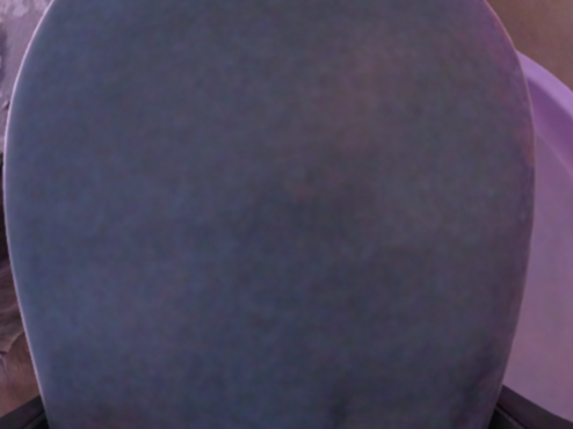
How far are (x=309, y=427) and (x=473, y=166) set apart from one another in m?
0.05

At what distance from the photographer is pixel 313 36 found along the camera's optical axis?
63 mm

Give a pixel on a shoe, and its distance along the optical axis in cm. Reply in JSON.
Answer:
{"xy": [316, 326], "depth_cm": 6.1}

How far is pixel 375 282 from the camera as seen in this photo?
62 mm

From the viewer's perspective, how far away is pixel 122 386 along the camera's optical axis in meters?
0.06

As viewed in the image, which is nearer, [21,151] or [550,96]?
[21,151]

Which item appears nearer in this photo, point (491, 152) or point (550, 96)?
point (491, 152)

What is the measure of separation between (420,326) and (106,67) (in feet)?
0.21

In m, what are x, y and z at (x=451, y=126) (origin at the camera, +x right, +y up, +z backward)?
(0.026, 0.014, -0.063)

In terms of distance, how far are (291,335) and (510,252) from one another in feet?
0.13

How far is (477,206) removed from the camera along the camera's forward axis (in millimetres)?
62

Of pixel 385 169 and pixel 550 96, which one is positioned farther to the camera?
pixel 550 96

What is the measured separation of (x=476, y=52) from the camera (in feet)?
0.21

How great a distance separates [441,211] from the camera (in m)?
0.06

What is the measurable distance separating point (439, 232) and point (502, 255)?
1.2 centimetres

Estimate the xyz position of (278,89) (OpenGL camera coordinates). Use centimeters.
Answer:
(-0.1, 1.9, -6.2)

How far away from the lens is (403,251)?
0.203 ft

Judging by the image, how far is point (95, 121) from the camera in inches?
2.42
